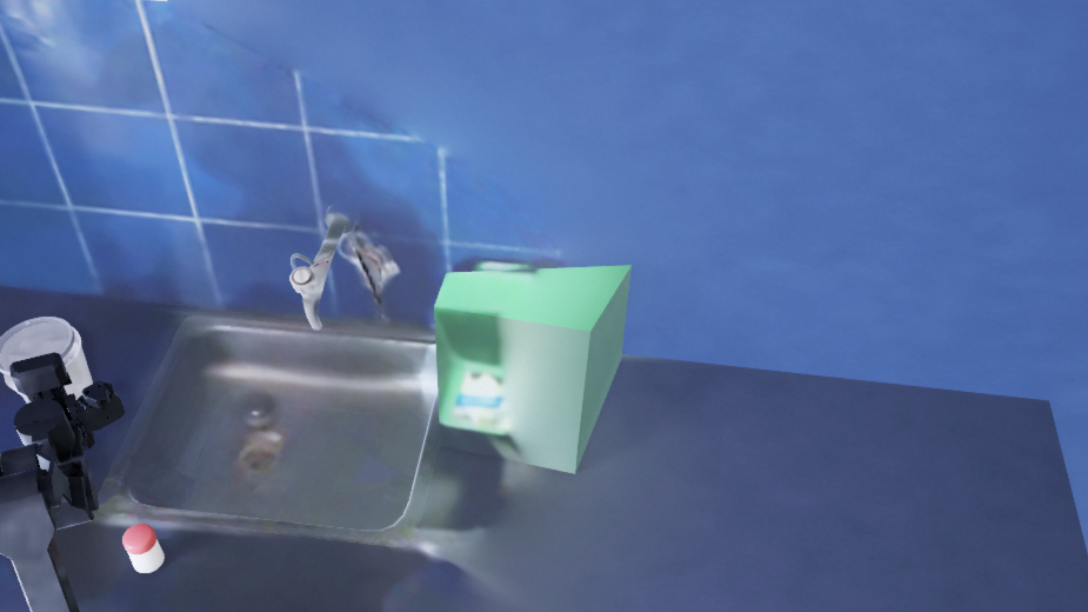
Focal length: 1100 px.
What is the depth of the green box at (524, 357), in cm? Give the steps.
Actual span ≈ 30.0 cm
Edge pixels: (514, 461), (534, 269)
Span in pixels = √((534 - 514)² + (461 - 269)²) = 193 px
Depth = focal length · actual span / span in pixels = 1100 · 30.0 / 193 = 171.0 cm
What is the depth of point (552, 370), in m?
1.624
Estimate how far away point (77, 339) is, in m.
1.676
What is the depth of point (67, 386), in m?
1.646
